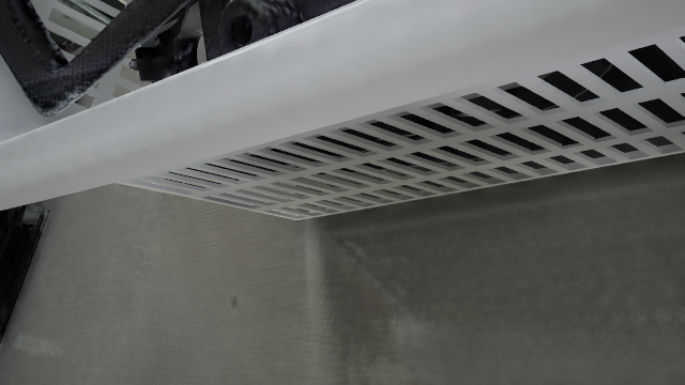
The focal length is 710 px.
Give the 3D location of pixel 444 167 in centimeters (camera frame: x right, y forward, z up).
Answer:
(3.1, 21.4, 0.8)

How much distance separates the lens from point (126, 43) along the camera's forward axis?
0.213m

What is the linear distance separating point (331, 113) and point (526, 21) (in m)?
0.035

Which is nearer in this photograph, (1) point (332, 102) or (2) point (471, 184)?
(1) point (332, 102)

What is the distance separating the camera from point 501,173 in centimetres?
22.1

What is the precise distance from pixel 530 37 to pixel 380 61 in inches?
0.86

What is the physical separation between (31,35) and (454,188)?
0.151m

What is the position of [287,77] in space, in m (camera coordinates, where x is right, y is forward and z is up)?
(-0.009, 0.110, 0.018)

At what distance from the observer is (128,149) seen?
139mm

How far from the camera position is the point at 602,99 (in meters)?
0.155

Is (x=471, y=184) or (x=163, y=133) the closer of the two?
(x=163, y=133)

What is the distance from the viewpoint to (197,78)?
12.9 centimetres

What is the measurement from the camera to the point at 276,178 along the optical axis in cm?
22.5

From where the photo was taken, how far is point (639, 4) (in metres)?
0.077

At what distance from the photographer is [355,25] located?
103 millimetres

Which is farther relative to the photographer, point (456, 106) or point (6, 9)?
point (6, 9)
